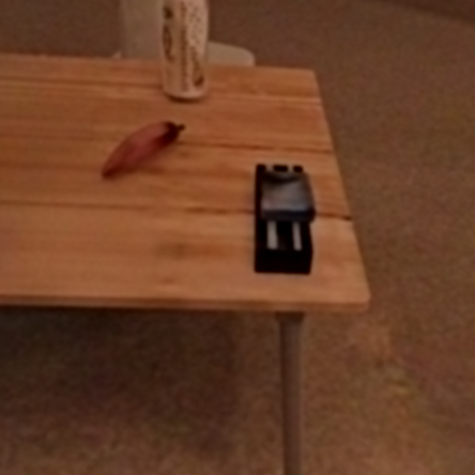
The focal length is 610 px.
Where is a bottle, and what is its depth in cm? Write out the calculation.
Location: (193, 52)
Opposite edges: (162, 32), (207, 32)
Size in the image = 207 - 162 = 45 px
True size ≈ 6.3 cm
Depth = focal length · true size / size in the image = 610 · 6.3 / 45 = 85.4 cm
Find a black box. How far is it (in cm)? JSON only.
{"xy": [278, 245], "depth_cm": 58.7}
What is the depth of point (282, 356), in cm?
62.3
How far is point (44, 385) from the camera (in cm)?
100.9
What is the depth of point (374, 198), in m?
1.59
